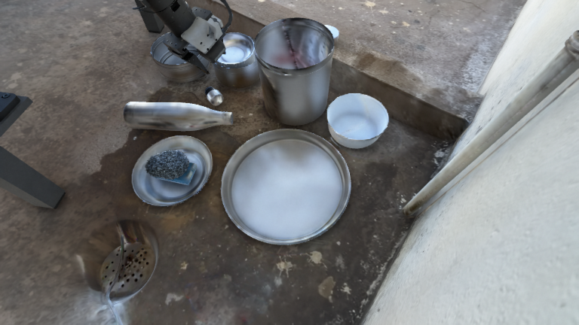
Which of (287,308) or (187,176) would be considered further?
(187,176)

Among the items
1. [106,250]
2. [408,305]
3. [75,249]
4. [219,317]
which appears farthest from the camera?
[106,250]

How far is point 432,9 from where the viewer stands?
108.7 centimetres

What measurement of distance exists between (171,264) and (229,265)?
0.376 ft

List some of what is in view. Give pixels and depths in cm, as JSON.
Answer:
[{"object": "white wall pipe", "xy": [534, 89], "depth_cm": 27.2}, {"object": "white bowl", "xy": [347, 129], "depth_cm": 67.7}, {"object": "steel water bottle", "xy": [149, 119], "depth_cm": 63.2}, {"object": "large round steel tray", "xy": [283, 173], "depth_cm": 62.2}, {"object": "tall steel container", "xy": [284, 62], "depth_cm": 71.1}]

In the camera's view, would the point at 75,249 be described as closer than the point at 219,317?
No

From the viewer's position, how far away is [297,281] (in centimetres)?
49.9

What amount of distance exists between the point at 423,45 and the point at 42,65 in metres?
1.201

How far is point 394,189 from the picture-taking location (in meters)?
0.593

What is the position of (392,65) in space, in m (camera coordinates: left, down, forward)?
(-0.265, -0.249, 0.692)

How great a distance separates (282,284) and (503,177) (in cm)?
38.5

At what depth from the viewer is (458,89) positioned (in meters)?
0.652

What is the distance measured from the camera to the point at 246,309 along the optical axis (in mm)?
477

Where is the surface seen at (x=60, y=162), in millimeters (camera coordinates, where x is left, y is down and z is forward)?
(535, -1, 629)

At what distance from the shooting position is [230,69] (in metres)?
0.694

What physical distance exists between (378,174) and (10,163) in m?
0.707

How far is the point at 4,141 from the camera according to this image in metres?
0.648

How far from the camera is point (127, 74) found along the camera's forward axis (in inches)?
30.57
